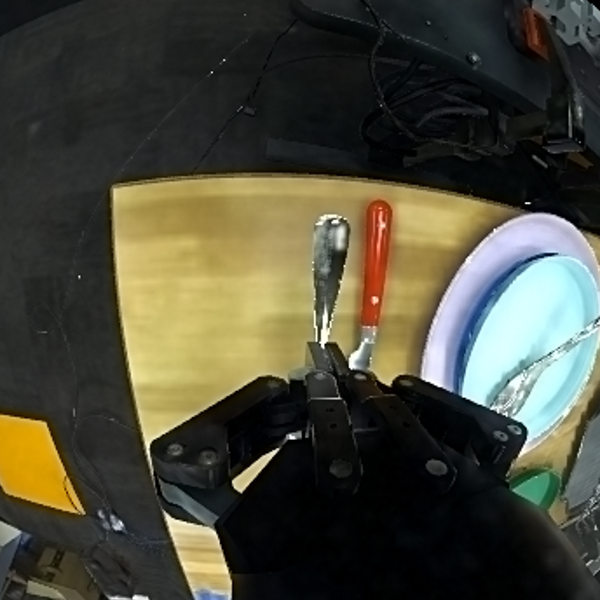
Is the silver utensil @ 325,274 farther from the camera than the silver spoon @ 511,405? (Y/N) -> N.
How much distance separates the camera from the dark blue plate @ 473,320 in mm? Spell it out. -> Two hundred sixteen millimetres.
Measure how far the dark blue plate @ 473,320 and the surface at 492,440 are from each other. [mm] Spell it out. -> One hundred fifty-one millimetres.
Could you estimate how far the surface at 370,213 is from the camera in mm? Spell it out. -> Two hundred two millimetres.
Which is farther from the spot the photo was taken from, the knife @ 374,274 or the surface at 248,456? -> The knife @ 374,274.
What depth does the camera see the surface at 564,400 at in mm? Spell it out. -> Two hundred fifty millimetres.
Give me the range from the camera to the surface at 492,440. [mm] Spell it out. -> Eighty-four millimetres.
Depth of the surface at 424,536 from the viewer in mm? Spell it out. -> Thirty-two millimetres.
